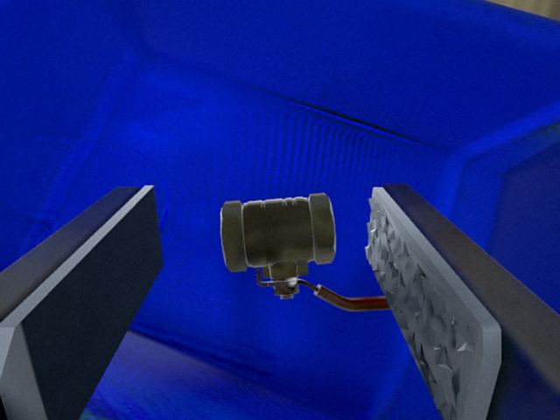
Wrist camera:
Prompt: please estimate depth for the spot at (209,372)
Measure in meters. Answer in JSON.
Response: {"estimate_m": 0.177}

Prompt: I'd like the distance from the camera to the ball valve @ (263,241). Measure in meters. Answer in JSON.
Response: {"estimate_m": 0.175}

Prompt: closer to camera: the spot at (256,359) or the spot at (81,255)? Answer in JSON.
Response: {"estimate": "spot at (81,255)"}

